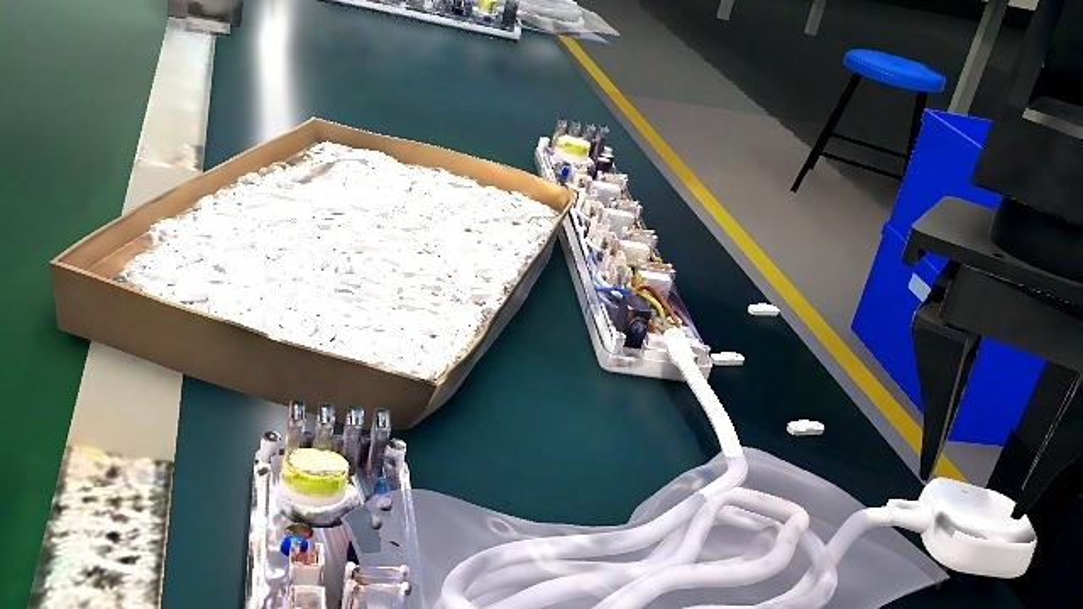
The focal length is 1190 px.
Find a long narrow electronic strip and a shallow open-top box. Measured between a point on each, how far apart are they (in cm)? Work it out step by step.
Long narrow electronic strip: at (608, 283), depth ≈ 69.4 cm
Shallow open-top box: at (168, 334), depth ≈ 53.7 cm
Gap in the image plane ≈ 20.8 cm
Depth gap = 69.4 - 53.7 = 15.7 cm
Straight-line distance = √(gap in the image plane² + depth gap²) = √(20.8² + 15.7²) = 26.1 cm
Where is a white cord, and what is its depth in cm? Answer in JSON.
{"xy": [687, 369], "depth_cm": 60.7}
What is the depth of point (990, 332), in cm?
41.5
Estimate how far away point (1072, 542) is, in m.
0.945
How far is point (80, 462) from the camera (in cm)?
46.9
